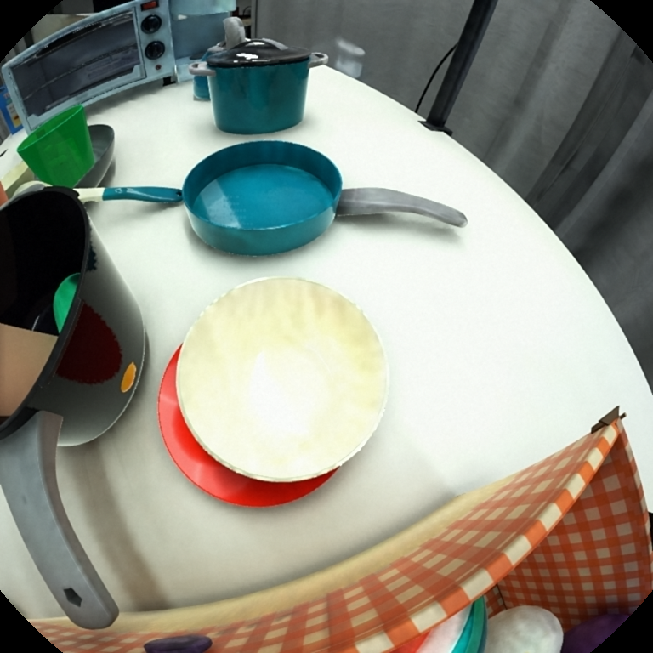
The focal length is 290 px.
what is distance of the spot at pixel (394,450) to the camera
Use centimetres. 13.4 centimetres
What depth would a depth sensor at the camera report for the dark grey pot near (52,238) (centimetres)? 10.4 centimetres
Between the cream bowl near (266,408) and the teal frying pan near (258,214), which is further from where the shot was taken? the teal frying pan
Depth to the spot at pixel (106,367), please. Use centimetres. 9.2 centimetres
farther from camera: the spot at pixel (174,261) than the spot at pixel (430,428)? Answer yes or no. yes
Give me the range from the camera to the spot at pixel (301,84). Use centimetres. 22.4 centimetres
Estimate depth: the spot at pixel (363,365). Use centimetres. 12.3 centimetres
